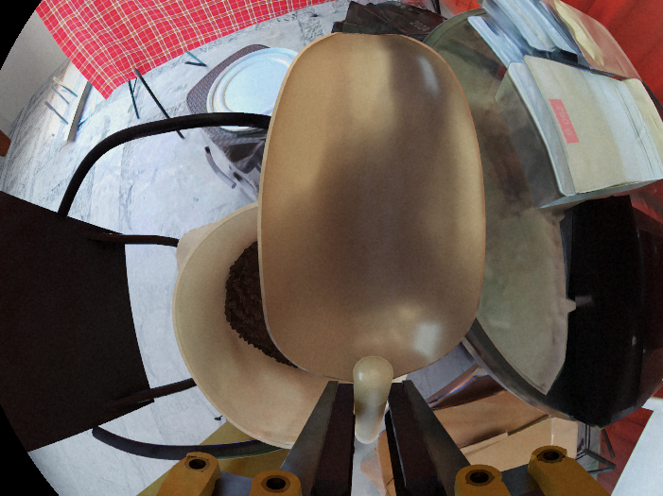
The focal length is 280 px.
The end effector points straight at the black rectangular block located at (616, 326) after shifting 19.7 centimeters right and 1.0 centimeters up.
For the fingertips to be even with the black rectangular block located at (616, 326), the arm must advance 3.5 centimeters.
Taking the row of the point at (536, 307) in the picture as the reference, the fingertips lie below it.
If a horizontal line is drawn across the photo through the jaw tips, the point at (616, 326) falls above it.
